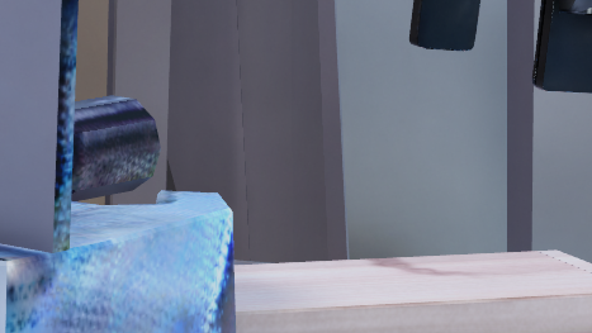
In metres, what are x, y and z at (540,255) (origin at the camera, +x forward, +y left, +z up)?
(1.707, -0.092, -0.033)

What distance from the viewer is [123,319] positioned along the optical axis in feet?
4.502

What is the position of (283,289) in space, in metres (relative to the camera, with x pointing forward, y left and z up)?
(1.622, 0.005, -0.044)

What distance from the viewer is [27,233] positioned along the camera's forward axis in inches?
52.94

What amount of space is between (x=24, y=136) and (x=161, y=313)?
84 millimetres

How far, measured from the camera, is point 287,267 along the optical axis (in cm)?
166.1

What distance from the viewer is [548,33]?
143.6 centimetres

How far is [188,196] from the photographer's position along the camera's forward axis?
144.2 centimetres

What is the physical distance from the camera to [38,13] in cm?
133.3

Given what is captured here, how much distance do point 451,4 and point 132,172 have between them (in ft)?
0.761

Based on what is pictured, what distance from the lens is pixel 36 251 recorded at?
1342mm

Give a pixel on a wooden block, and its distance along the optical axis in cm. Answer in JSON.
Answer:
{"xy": [387, 288], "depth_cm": 163.2}

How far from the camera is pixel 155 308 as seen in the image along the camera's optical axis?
138.8 centimetres
